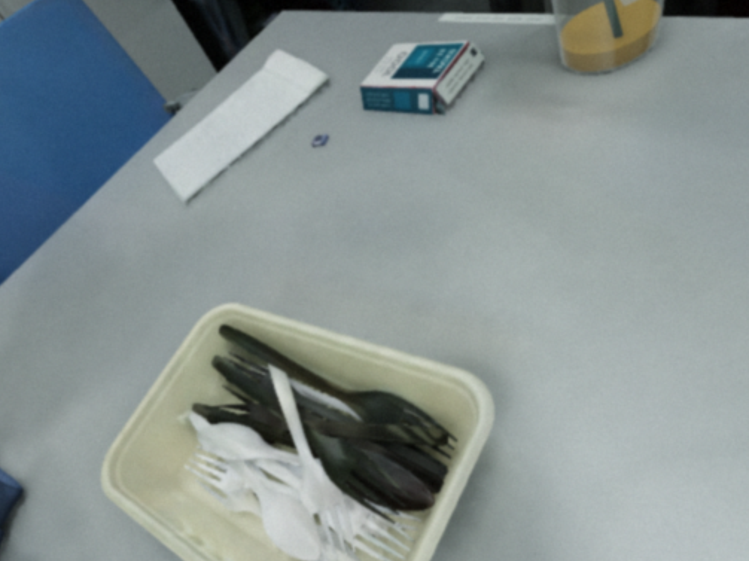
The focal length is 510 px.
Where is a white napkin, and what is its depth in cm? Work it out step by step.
Position in the image: (267, 94)
Edge pixels: (168, 182), (306, 62)
Span in pixels = sqrt((306 - 168)**2 + (182 - 62)**2) = 183 px
Actual span ~ 21.5 cm
Distance = focal length * actual span / span in pixels = 510 * 21.5 / 183 = 59.9 cm
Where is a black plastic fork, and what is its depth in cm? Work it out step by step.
Position in the image: (347, 457)
Edge pixels: (335, 485), (363, 452)
Span in pixels = sqrt((363 - 335)**2 + (485 - 452)**2) = 43 px
Actual span ~ 2.5 cm
Distance = focal length * actual span / span in pixels = 510 * 2.5 / 43 = 29.7 cm
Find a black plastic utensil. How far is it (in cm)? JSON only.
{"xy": [416, 487], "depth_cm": 26.4}
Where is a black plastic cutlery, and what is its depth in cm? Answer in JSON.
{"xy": [353, 399], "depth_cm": 30.8}
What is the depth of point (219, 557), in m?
0.27
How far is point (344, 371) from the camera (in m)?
0.32
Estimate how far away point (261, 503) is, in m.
0.30
